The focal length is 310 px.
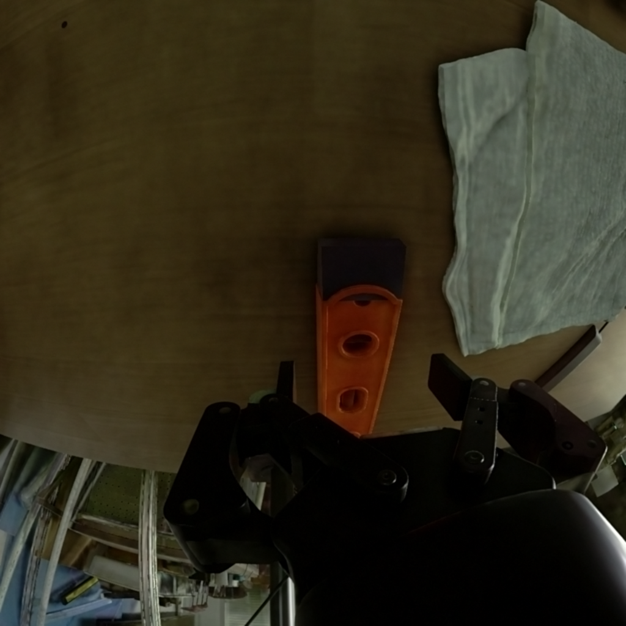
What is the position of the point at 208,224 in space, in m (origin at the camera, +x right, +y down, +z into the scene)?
(-0.052, -0.044, 0.142)

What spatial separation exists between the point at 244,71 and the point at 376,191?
8.2 cm

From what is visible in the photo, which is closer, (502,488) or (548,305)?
(502,488)

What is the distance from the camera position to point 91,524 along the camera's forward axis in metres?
0.629

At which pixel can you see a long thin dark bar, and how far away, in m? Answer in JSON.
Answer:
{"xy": [551, 378], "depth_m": 0.240}

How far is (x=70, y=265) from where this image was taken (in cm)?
14.7

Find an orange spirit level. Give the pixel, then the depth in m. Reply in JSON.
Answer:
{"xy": [343, 318], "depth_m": 0.164}

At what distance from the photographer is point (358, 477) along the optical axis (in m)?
0.070

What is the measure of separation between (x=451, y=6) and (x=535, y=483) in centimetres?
18.4

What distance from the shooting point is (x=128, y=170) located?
4.70 inches

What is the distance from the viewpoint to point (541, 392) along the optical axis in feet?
0.339

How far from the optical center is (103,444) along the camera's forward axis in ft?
0.979

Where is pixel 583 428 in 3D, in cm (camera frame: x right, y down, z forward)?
(9.8, 4.2, 7.5)

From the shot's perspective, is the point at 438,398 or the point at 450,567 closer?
the point at 450,567

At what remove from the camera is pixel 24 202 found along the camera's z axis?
0.382ft

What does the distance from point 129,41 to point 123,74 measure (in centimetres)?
1.7

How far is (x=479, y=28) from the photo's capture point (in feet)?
0.268

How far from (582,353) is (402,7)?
0.317m
